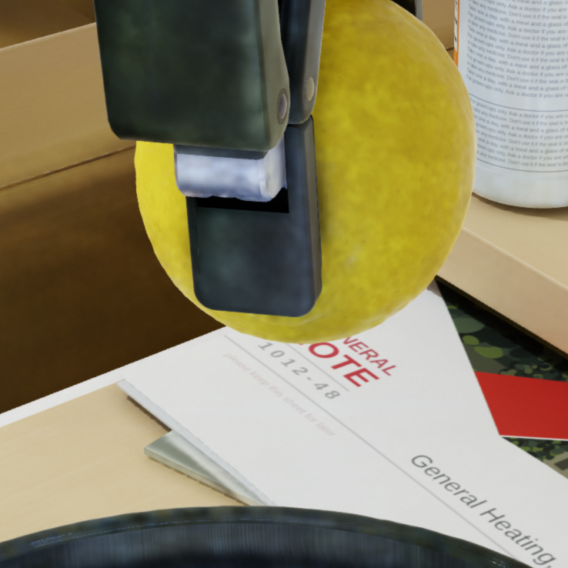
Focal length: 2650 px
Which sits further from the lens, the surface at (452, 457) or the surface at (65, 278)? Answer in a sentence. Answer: The surface at (65, 278) is further away.
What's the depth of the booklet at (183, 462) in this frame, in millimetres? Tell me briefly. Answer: Depth: 689 millimeters.
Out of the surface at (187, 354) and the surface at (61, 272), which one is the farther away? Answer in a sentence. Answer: That's the surface at (61, 272).
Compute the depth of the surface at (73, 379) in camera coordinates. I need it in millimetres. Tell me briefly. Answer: Somewhere near 869 millimeters.
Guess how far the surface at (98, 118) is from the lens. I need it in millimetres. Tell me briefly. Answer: 865 millimeters or so.
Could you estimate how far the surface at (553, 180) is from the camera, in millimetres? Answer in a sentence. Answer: It's 730 millimeters away.
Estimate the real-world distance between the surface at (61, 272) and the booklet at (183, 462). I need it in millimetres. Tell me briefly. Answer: ~172 millimeters
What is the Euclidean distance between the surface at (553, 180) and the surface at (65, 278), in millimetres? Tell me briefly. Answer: roughly 189 millimeters
